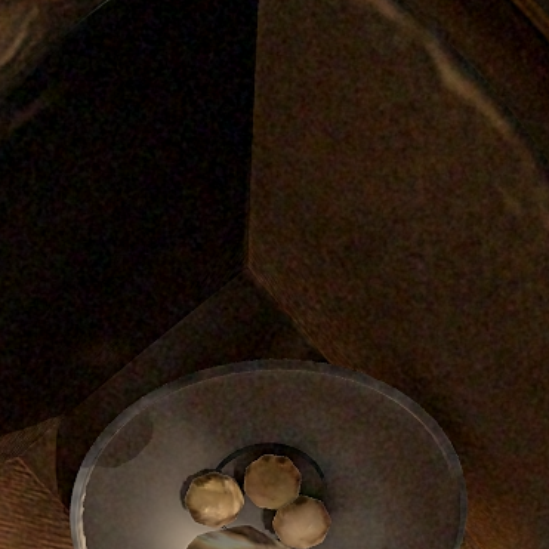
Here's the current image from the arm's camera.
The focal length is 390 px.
<question>what is distance of the spot at pixel column 497, row 401 to the camera
(A) 4.1 centimeters
(B) 8.5 centimeters
(C) 35.8 centimeters
(D) 17.4 centimeters</question>
<answer>(D) 17.4 centimeters</answer>
<question>Does the spot at pixel column 123, row 312 fall at a range of less than 40 centimeters from the camera?
(A) No
(B) Yes</question>
<answer>(B) Yes</answer>
<question>I'm checking: the spot at pixel column 296, row 255 further than 50 centimeters from the camera?
(A) Yes
(B) No</question>
<answer>(B) No</answer>
